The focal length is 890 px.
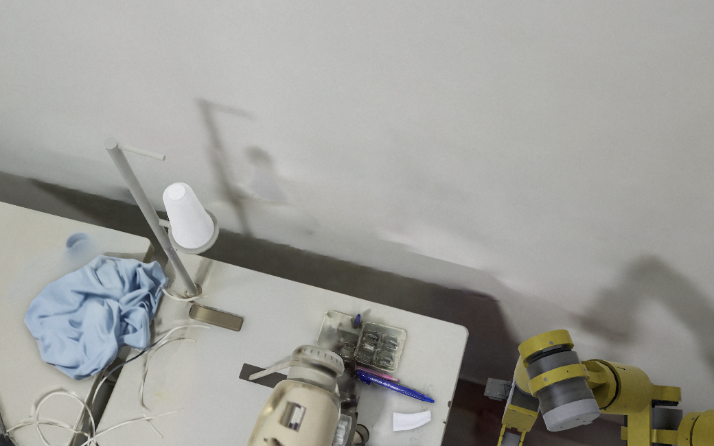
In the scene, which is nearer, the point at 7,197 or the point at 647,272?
the point at 647,272

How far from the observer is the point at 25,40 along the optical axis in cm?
138.3

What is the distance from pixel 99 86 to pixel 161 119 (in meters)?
0.11

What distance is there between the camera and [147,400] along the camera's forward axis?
151.9 centimetres

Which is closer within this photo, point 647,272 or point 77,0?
point 77,0

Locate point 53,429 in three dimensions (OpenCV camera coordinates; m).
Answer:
(-0.516, 0.351, 1.506)

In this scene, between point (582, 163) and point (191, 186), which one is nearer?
point (582, 163)

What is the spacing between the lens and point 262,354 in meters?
1.55

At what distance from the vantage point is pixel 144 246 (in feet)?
5.40

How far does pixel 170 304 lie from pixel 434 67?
2.341ft

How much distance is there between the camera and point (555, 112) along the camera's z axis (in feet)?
3.79

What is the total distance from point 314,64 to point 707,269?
70.1 cm

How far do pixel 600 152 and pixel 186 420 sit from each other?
80.6cm

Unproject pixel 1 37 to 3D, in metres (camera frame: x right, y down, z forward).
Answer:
(-0.564, -0.294, 1.397)

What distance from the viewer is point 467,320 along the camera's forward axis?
6.323ft

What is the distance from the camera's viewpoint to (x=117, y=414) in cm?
151.0

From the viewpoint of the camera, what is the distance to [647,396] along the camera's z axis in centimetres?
117.0
